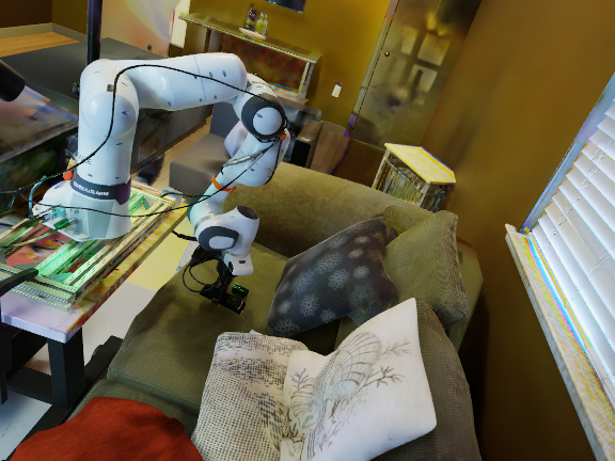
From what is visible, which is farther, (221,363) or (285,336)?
(285,336)

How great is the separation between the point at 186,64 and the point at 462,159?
218.9 cm

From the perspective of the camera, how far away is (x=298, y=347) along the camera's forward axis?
1.304m

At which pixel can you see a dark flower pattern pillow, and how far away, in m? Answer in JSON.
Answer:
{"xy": [338, 292], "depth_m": 1.419}

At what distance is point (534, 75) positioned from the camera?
2.033 m

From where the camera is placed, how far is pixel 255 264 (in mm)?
1801

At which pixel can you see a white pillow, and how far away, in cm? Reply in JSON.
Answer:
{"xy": [358, 380], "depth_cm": 95.7}

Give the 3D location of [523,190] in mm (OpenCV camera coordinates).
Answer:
(851, -157, 1717)

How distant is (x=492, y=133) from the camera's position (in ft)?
7.740

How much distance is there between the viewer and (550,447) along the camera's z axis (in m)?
1.057

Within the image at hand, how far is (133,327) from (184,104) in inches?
27.38

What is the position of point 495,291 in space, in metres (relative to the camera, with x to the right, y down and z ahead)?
(0.713, 0.232, 1.657)

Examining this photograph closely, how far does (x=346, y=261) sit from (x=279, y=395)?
0.508 metres

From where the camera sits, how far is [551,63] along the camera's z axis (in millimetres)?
1875

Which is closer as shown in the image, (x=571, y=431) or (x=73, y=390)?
(x=571, y=431)

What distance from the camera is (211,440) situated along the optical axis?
39.18 inches

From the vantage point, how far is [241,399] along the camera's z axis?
1.083m

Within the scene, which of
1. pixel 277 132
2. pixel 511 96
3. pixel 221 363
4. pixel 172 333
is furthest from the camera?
pixel 511 96

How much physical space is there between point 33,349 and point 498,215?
1.846 metres
